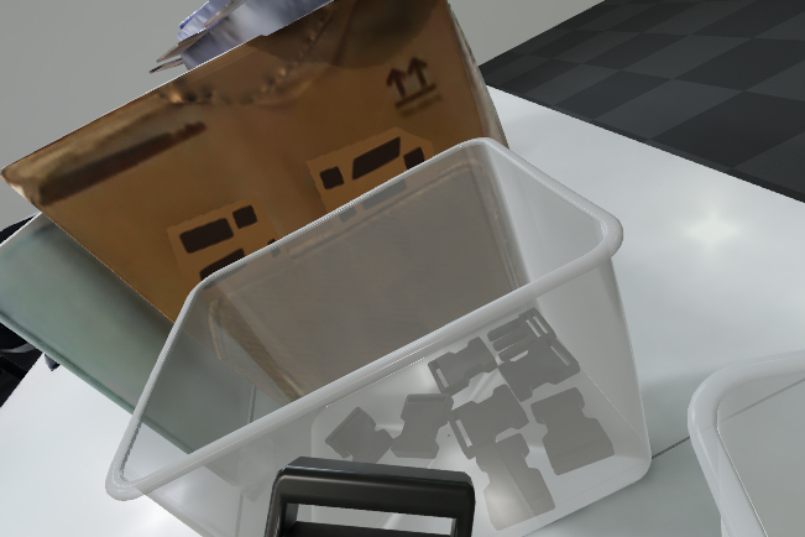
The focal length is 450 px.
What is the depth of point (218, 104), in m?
0.344
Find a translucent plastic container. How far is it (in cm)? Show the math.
Position in the image: (522, 311)
Edges: (160, 506), (616, 278)
Span in the image = sqrt((616 - 160)**2 + (506 - 278)**2) = 510 px
Actual span ~ 24.5 cm
Distance = focal length * actual span / span in the image = 450 * 24.5 / 510 = 21.6 cm
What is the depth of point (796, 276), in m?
0.375
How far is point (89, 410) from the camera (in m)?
0.694
